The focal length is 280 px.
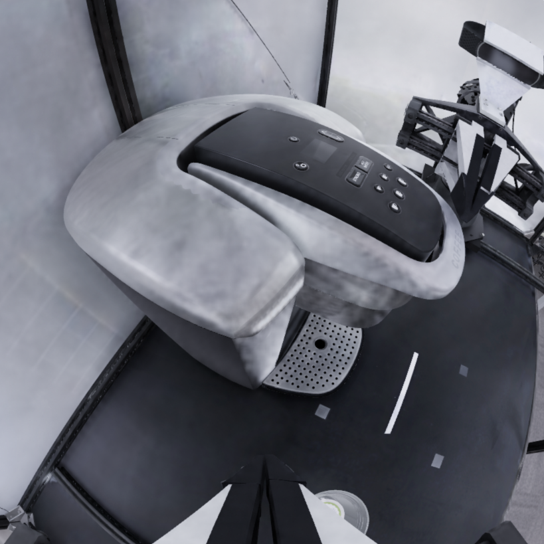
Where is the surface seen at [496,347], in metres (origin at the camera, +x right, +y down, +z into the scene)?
(0.454, 0.145, 0.411)

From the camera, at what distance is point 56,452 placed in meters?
0.273

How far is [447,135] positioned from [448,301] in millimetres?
395

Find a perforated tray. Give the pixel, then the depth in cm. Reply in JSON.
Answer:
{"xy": [317, 389], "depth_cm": 35.2}

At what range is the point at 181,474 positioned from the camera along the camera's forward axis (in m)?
0.302

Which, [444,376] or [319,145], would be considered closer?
[319,145]

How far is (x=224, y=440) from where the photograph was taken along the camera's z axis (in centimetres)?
33.6

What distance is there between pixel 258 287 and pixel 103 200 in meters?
0.117

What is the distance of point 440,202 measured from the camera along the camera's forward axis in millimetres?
176

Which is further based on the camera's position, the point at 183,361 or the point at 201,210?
the point at 183,361

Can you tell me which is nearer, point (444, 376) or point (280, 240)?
point (280, 240)

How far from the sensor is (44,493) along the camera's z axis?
0.782ft

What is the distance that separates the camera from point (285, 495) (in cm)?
6.8

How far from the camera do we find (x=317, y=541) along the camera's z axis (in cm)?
4.4

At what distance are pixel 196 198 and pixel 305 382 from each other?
30.0cm

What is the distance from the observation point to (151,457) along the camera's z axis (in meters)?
0.312

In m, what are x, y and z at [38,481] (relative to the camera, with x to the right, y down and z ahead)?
(-0.381, 0.338, 0.235)

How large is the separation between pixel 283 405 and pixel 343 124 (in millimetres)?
366
